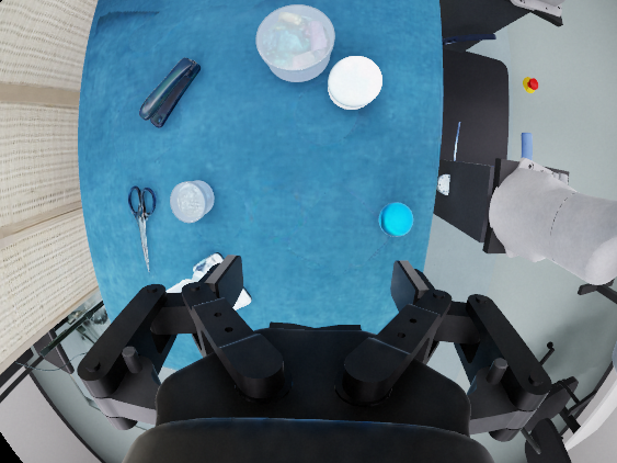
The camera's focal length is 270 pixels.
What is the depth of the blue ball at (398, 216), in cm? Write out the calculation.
Real size ≈ 4.9 cm
Endpoints: (384, 231), (408, 207)
Size in the image = √((408 − 384)² + (231 − 207)²) = 34 px
Depth = focal length × real size / size in the image = 270 × 4.9 / 34 = 38.9 cm
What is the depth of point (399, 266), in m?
0.14
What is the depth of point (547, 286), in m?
1.32
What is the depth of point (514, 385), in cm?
5.2
